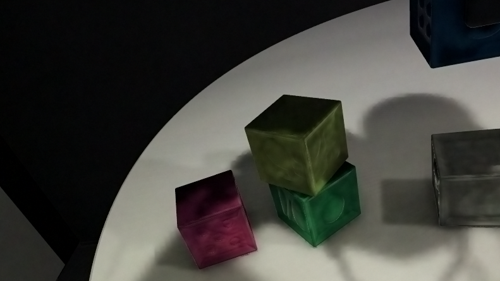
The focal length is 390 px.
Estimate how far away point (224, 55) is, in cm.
103.9
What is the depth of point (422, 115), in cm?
43.6
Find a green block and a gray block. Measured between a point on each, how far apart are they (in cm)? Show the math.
Green block: pixel (324, 219), depth ≈ 31.6 cm
Gray block: pixel (468, 174), depth ≈ 27.3 cm
Gap in the image plane ≈ 10.0 cm
Depth gap = 31.6 - 27.3 = 4.3 cm
Straight-line distance = √(gap in the image plane² + depth gap²) = √(10.0² + 4.3²) = 10.9 cm
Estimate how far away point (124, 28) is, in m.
1.02
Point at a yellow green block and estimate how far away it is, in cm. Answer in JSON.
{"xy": [301, 160], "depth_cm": 27.9}
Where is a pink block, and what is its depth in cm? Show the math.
Position in the image: (208, 235)
Opposite edges: (198, 180), (225, 260)
Apparent span = √((225 - 198)² + (260 - 180)²) = 84 px
True span ≈ 7.4 cm
Depth = focal length × true span / apparent span = 390 × 7.4 / 84 = 34.4 cm
